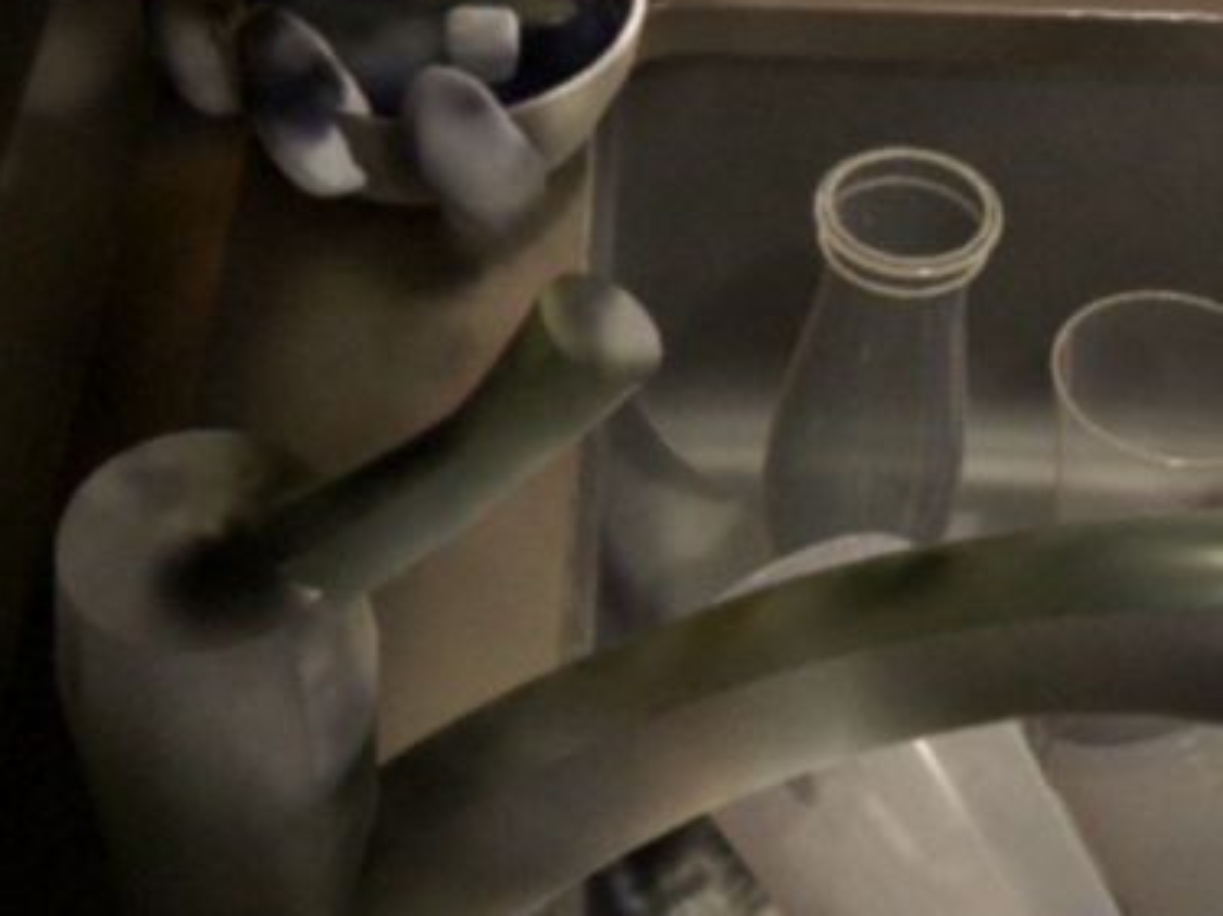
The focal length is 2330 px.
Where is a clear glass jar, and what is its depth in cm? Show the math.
Location: (875, 298)
Endpoints: (799, 347), (965, 373)
Size in the image = √((965 - 799)² + (373 - 347)²) = 168 px
Actual size ≈ 5.3 cm
Distance = focal length · actual size / size in the image = 2330 · 5.3 / 168 = 73.5 cm
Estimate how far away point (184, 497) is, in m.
0.351
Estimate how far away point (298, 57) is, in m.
0.616
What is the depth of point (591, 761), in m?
0.369
